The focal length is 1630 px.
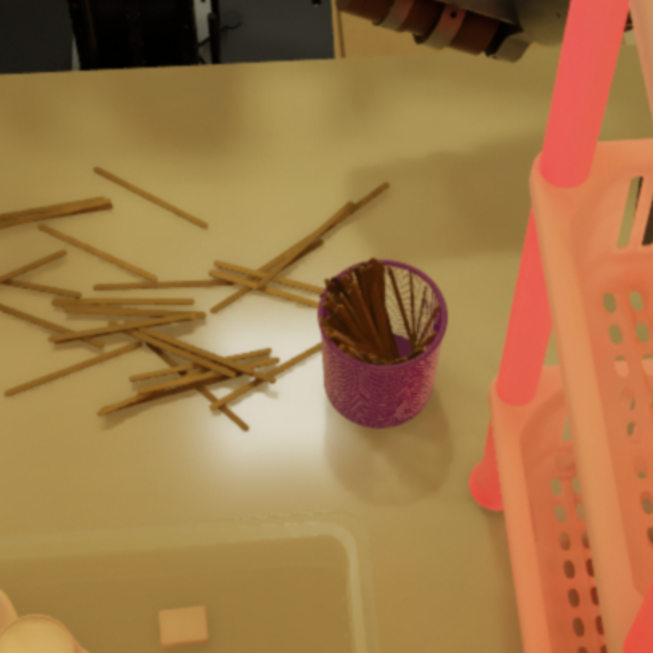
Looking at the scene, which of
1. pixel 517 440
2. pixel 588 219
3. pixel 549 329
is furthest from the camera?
pixel 517 440

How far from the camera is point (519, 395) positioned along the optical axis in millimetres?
1022

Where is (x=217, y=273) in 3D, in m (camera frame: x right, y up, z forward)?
(-0.084, 0.041, 1.258)

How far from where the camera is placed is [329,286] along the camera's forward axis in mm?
1142

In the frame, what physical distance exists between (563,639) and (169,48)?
3.638ft

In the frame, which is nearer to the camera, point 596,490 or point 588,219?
point 596,490

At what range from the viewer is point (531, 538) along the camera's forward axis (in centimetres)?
98.8

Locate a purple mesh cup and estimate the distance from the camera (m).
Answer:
(361, 403), 1.164 m

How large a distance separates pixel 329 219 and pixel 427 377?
18.6 centimetres

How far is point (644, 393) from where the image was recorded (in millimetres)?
871

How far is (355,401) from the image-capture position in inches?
45.93

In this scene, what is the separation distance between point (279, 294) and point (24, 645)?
0.360m

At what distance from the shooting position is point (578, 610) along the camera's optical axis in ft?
3.472

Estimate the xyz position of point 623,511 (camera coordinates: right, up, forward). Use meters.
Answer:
(0.153, -0.095, 0.836)

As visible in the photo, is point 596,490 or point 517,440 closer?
point 596,490

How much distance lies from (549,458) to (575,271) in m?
0.335

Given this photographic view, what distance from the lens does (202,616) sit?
111.1 cm

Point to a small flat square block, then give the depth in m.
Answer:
(191, 618), 1.111 m

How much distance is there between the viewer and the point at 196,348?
1.217m

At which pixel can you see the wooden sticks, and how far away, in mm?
[360,321], 1156 mm
